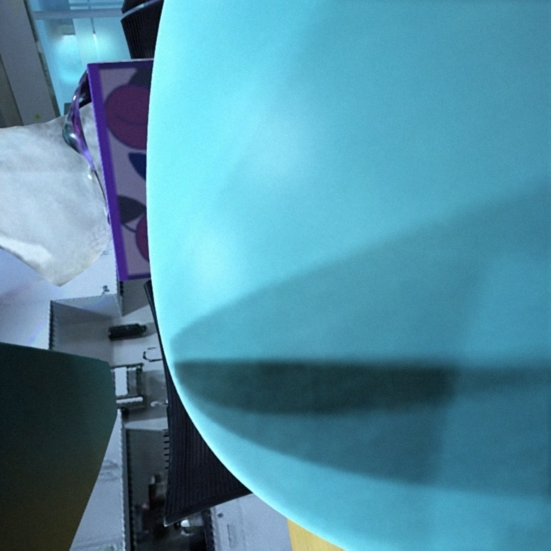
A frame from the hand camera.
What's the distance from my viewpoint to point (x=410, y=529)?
I'd estimate 3.3 in.
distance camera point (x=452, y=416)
2.7 in from the camera.
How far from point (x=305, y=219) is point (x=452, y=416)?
approx 1.1 in
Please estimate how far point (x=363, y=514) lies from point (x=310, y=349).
Just about 1.2 in.
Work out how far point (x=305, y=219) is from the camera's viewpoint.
The depth is 2.7 in.
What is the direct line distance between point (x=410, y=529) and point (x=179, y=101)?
It's about 2.7 in.
